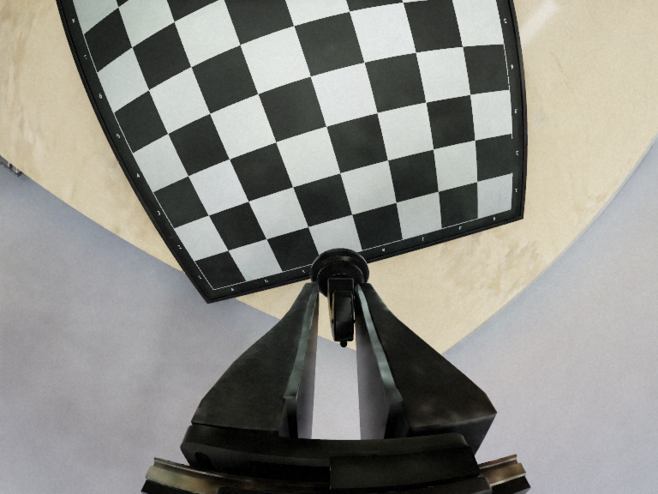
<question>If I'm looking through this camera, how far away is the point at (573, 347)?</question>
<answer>approx. 26.1 cm</answer>
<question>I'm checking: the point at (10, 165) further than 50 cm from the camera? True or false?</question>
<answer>false</answer>
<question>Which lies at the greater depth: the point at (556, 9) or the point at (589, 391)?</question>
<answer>the point at (589, 391)</answer>
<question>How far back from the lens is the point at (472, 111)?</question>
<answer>approx. 18.2 cm</answer>
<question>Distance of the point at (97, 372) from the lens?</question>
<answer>approx. 17.8 cm</answer>
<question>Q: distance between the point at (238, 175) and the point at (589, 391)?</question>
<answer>approx. 42.3 cm</answer>
